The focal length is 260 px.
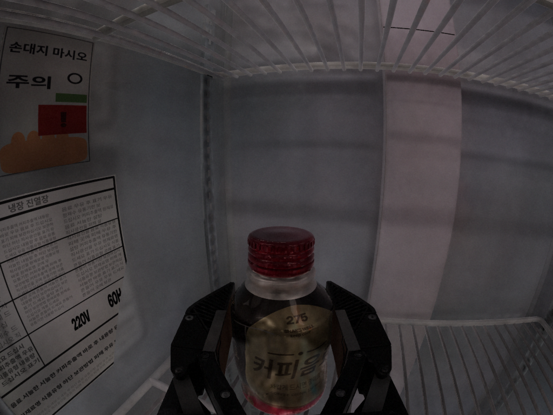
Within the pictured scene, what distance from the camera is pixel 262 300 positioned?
0.133 m

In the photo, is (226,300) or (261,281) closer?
(261,281)

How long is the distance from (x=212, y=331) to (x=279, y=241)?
60mm

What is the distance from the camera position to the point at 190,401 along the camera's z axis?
83 mm

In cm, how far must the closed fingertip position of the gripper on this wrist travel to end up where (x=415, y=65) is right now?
22.6

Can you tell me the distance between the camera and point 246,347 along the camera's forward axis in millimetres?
138

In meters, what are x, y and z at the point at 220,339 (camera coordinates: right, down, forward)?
(-0.029, 0.068, 0.122)

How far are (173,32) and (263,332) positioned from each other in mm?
189

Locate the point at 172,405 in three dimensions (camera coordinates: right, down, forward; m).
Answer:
(-0.042, 0.080, 0.081)

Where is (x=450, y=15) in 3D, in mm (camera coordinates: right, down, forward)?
(94, -103, 94)

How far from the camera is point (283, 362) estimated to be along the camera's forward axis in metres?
0.129

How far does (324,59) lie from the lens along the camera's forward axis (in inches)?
8.13

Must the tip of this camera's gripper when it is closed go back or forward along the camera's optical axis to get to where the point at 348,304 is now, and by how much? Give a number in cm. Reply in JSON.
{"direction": "back", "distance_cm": 3.7}

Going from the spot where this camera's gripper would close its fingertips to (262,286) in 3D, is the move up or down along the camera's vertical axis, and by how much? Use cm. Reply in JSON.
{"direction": "up", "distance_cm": 2.3}

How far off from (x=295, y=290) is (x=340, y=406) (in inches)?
2.60

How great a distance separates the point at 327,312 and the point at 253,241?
5.8cm

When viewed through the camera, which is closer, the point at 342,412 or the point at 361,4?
the point at 342,412

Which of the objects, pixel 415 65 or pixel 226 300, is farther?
pixel 415 65

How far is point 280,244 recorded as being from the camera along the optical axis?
0.130 m

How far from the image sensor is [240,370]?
0.493ft

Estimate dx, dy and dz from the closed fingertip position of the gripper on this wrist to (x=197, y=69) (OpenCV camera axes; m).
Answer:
(-0.079, -0.198, 0.036)

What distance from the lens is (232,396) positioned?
0.084 metres

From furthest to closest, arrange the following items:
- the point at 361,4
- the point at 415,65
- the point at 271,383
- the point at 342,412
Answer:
1. the point at 415,65
2. the point at 271,383
3. the point at 361,4
4. the point at 342,412

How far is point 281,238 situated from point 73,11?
0.549 ft

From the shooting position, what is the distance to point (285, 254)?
0.131m

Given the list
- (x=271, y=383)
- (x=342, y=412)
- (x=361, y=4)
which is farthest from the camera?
(x=271, y=383)

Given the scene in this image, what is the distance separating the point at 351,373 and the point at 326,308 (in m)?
0.048
